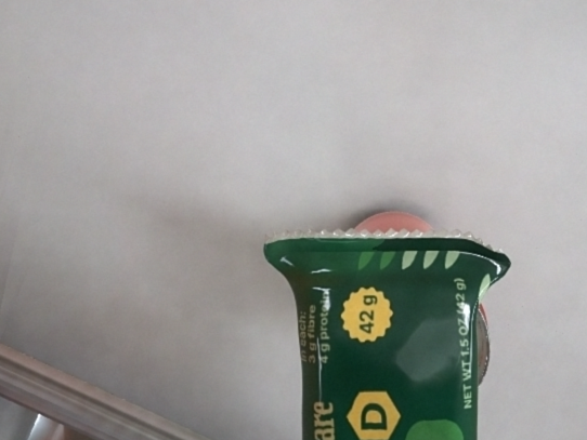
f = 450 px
The green candy bar at 414,423 lies at roughly 9.6 cm from the camera.
The spot at 68,297 lies at roughly 28.5 cm from the camera.
The spot at 383,320 lies at roughly 9.6 cm from the camera.
The spot at 531,160 lies at roughly 22.4 cm from the camera.
The spot at 175,274 lies at roughly 27.1 cm from the camera.
